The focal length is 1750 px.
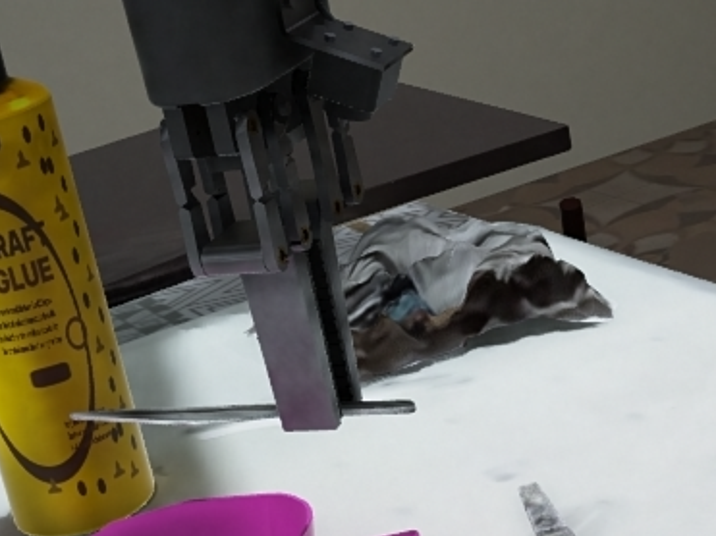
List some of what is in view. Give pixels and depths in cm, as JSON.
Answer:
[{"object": "crumpled grey rag", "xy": [496, 280], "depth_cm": 82.5}, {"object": "steel tweezers", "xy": [174, 419], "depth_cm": 62.4}]

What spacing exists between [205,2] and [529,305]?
0.339 meters

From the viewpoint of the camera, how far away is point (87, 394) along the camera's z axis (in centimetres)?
71.1

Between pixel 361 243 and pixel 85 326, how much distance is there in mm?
210

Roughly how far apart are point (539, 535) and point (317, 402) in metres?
0.100

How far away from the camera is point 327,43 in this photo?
0.559m

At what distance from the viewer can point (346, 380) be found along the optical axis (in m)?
0.620

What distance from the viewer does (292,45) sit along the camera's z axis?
57.2cm

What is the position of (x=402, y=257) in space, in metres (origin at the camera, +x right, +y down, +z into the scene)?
(0.022, -0.005, 0.872)

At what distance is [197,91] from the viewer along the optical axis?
54.4 centimetres

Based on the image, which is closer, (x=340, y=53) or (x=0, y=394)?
(x=340, y=53)

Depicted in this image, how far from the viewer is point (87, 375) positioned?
27.95 inches

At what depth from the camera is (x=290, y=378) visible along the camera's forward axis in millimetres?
606

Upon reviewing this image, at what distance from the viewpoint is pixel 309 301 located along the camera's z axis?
1.947 ft

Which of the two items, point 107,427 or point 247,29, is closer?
point 247,29

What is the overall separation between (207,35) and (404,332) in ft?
1.024

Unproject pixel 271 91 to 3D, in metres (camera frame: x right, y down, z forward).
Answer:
(-0.028, -0.058, 0.577)

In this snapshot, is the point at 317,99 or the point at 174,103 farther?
the point at 317,99
